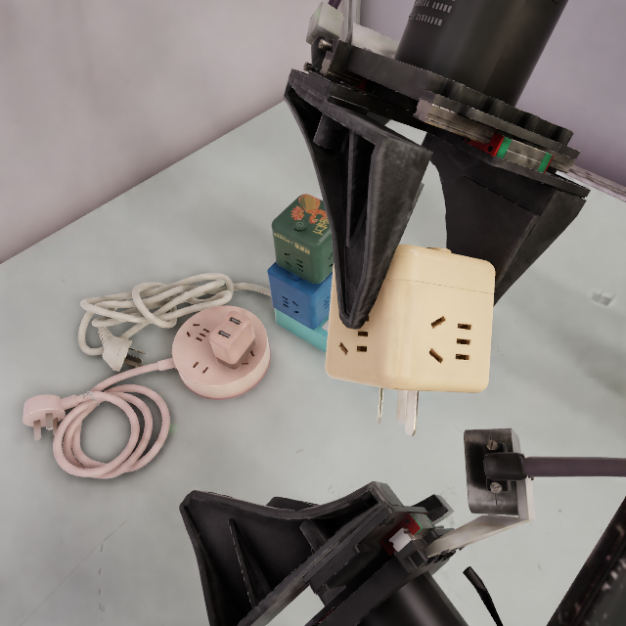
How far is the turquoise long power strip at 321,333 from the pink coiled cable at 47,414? 283 mm
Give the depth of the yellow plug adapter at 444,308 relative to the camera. 206 mm
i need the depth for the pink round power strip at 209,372 515 mm
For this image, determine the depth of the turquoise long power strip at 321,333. 538 mm
